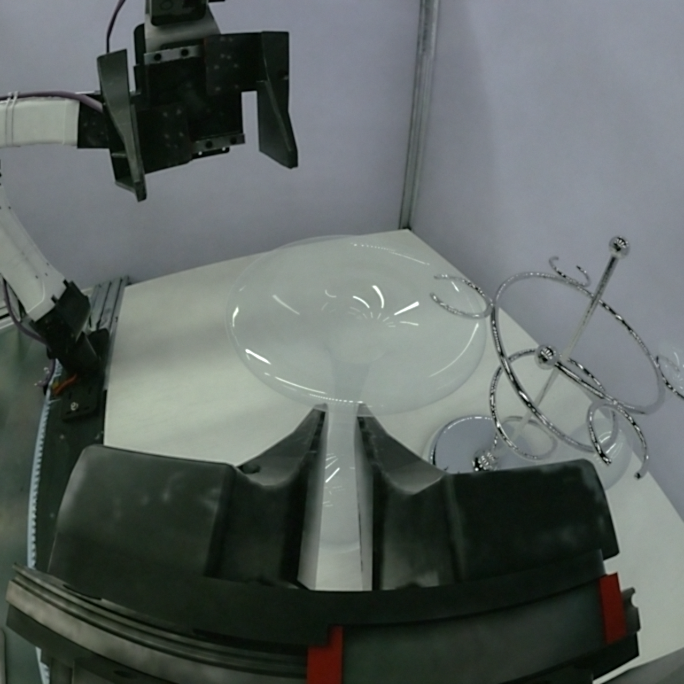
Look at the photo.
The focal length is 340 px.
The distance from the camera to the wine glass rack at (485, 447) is 14.6 inches.
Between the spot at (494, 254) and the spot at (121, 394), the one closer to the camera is the spot at (121, 394).
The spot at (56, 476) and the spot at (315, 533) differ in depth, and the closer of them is the spot at (315, 533).
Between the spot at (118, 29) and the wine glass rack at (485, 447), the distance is 36.1 inches.
